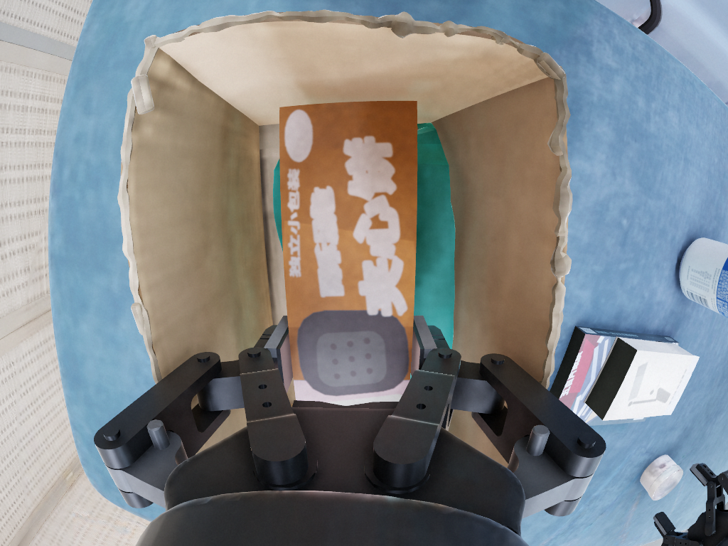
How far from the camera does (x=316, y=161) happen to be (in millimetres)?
125

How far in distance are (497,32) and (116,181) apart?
281 mm

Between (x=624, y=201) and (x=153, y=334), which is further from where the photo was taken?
(x=624, y=201)

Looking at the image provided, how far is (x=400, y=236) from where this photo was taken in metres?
0.13

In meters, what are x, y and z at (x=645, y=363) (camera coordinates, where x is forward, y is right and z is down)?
(0.224, 0.235, 0.076)

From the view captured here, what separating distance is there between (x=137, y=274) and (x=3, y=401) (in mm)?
784

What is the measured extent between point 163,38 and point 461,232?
171 mm

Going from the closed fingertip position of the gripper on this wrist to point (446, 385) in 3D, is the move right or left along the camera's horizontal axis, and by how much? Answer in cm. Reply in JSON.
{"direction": "right", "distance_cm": 2.8}

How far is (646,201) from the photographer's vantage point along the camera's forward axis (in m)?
0.23

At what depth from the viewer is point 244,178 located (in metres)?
0.19

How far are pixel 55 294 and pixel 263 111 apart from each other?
0.926 ft

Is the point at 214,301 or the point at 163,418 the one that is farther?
the point at 214,301

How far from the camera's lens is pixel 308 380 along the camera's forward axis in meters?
0.15

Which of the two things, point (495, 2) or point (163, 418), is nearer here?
point (163, 418)

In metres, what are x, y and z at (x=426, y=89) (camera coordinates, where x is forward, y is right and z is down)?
(0.139, 0.027, -0.080)

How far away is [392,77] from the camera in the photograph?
119 mm

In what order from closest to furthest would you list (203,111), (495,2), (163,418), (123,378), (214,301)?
(163,418)
(203,111)
(214,301)
(495,2)
(123,378)

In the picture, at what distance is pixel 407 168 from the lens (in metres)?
0.13

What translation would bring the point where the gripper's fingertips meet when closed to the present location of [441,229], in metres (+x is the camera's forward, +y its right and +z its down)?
(0.028, 0.048, -0.054)

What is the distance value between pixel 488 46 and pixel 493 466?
0.360 feet

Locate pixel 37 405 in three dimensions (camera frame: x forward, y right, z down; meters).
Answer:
(0.530, -0.758, 0.308)

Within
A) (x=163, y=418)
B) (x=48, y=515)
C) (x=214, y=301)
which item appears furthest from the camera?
(x=48, y=515)

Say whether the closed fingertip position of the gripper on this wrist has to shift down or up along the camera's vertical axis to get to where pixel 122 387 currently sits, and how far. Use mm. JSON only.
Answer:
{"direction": "down", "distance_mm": 83}

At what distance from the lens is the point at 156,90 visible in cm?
8.6

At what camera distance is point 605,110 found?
21.7 cm

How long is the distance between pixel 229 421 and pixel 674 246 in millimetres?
387

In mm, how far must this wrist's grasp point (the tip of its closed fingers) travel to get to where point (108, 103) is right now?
268
